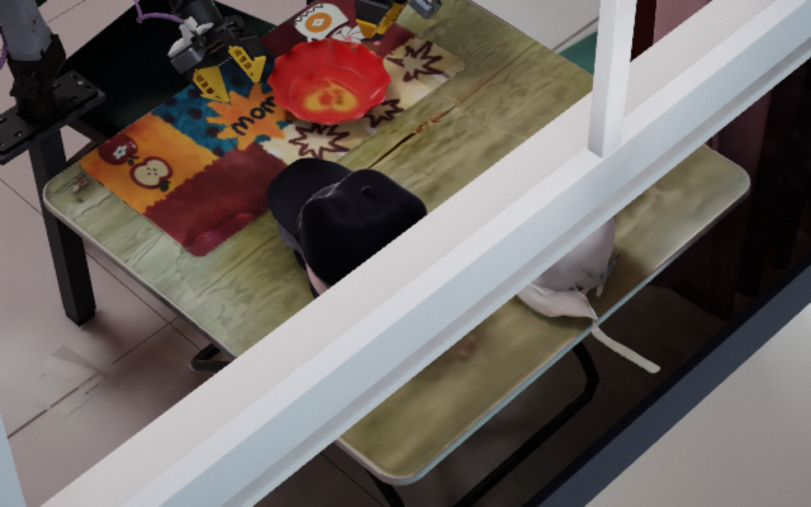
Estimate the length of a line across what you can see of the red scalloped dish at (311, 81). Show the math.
True size ≈ 18.7 cm
Edge pixels: (272, 72), (385, 90)
Apparent size = √((385 - 272)² + (90 - 72)²) = 114 px
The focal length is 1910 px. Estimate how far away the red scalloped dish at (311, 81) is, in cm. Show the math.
Distance from the camera = focal length · true size / apparent size = 1910 · 18.7 / 114 = 313.3 cm
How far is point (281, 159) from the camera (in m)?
3.031
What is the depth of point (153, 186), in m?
2.993
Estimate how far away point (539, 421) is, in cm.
329.5
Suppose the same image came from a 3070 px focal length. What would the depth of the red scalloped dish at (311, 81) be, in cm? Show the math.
Distance from the camera = focal length · true size / apparent size = 3070 · 18.7 / 114 = 503.6 cm
